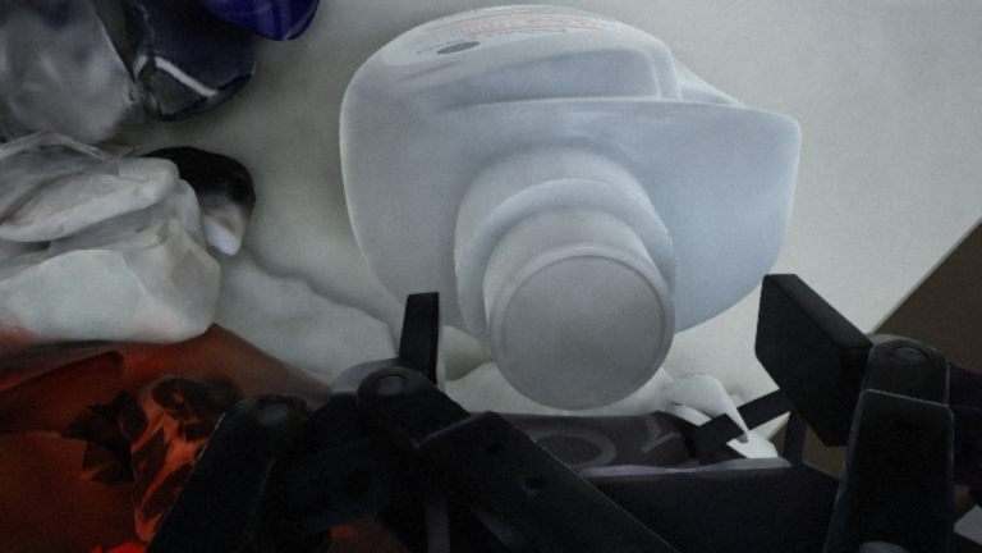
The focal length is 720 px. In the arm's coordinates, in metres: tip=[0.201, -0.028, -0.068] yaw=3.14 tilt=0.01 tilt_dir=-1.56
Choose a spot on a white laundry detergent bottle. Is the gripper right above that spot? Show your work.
White laundry detergent bottle: pixel (545, 123)
Spot straight below the gripper: (587, 289)
Error right in the image ≈ -0.007 m
Error up in the image ≈ 0.037 m
Image right, in the arm's axes = (cos(yaw), sin(yaw)) = (cos(3.14), sin(3.14)) = (-1.000, 0.002)
Image up, in the arm's axes = (-sin(yaw), cos(yaw)) = (-0.002, -1.000)
Move = error right × image right + error up × image up = -0.007 × (-1.000, 0.002) + 0.037 × (-0.002, -1.000) = (0.007, -0.037) m
Target = tip + move = (0.201, -0.028) + (0.007, -0.037) = (0.208, -0.065) m
Length of the move = √(0.007² + (-0.037)²) = 0.038 m
Lined up (within 0.02 m)? 0.038 ≥ 0.02, so no
